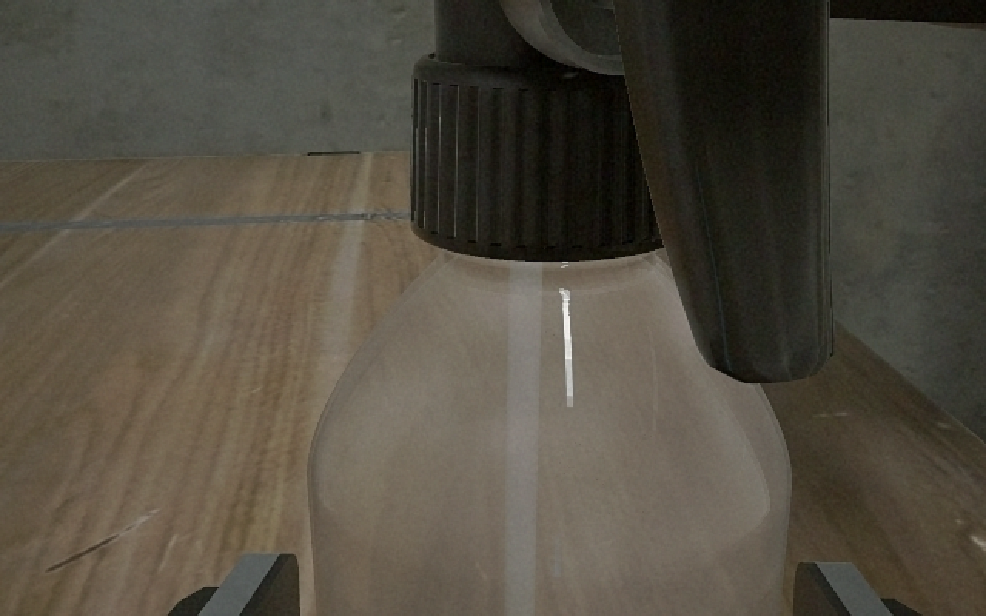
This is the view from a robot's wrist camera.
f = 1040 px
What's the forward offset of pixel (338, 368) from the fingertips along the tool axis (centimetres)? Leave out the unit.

25.6

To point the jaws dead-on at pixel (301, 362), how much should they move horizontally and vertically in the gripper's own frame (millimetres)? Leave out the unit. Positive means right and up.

(-96, -18)

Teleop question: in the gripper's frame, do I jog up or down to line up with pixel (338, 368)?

down

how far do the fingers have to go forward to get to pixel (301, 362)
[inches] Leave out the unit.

10.3

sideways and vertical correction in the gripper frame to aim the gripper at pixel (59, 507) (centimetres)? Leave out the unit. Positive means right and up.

(-14.3, -3.8)

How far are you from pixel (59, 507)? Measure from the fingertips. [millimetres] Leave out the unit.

209

